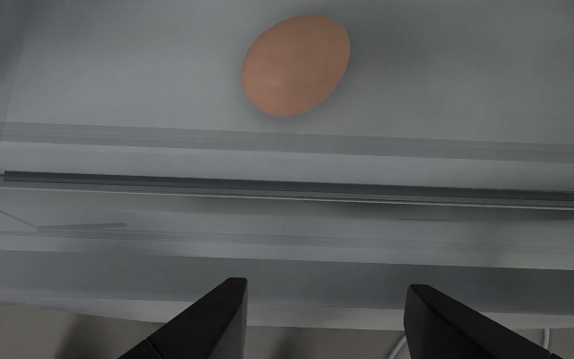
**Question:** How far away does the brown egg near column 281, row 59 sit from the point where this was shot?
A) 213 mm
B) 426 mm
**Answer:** A)

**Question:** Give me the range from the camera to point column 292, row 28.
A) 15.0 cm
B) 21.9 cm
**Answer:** B)

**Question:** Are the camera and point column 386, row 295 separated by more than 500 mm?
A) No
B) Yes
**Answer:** A)

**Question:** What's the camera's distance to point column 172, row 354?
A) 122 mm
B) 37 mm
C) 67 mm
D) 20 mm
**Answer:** C)

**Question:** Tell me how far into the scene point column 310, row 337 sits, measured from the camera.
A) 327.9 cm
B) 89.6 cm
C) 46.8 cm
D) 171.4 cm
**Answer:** B)

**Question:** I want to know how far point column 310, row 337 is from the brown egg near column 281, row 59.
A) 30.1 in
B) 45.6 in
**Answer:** A)

